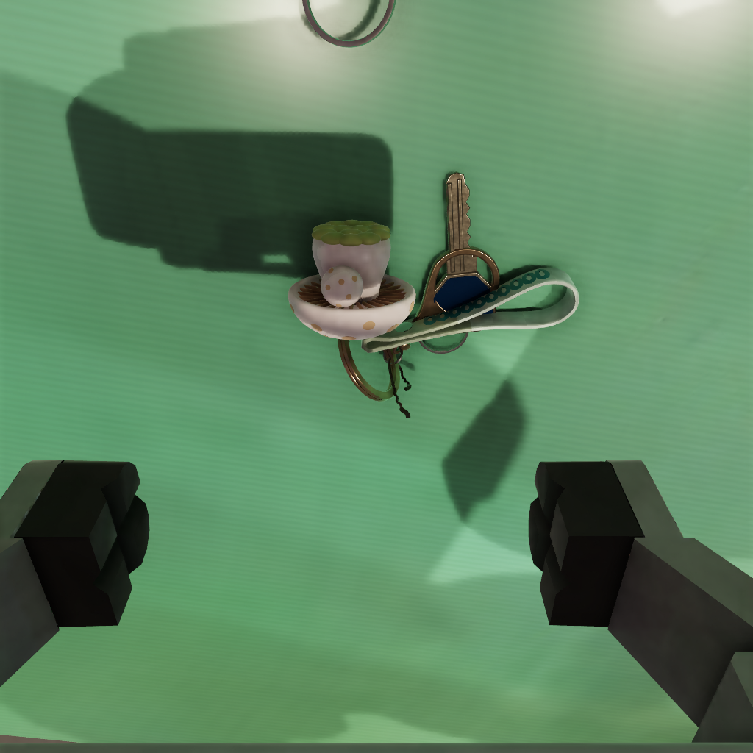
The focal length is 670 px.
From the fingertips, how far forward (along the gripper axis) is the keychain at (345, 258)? Approximately 10.7 centimeters.
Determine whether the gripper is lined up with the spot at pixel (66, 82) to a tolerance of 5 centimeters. No.
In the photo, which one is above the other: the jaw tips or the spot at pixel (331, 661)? The jaw tips.
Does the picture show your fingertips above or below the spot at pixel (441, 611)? Above.
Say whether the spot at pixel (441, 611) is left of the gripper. No.
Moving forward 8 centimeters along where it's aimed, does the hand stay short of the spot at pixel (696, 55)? Yes.
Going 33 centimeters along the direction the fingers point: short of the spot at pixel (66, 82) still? No.
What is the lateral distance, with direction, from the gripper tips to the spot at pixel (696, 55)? Right by 10.0 centimeters.
